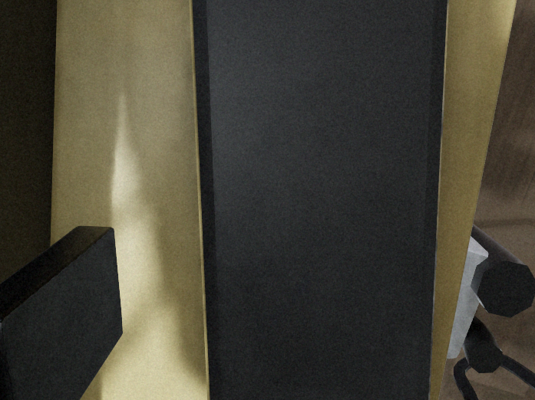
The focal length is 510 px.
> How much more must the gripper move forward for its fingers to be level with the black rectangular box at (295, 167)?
30mm
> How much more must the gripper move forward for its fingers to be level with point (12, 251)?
36mm
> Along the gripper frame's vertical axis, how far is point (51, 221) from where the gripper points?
14mm down
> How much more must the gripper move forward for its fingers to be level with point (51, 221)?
61mm
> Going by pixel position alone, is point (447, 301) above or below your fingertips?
below
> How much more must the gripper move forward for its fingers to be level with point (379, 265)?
28mm
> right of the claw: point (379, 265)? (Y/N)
Y
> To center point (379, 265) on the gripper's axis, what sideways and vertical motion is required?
15mm to the right and 15mm down
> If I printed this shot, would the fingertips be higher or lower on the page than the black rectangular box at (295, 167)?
lower
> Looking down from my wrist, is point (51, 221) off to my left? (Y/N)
Y
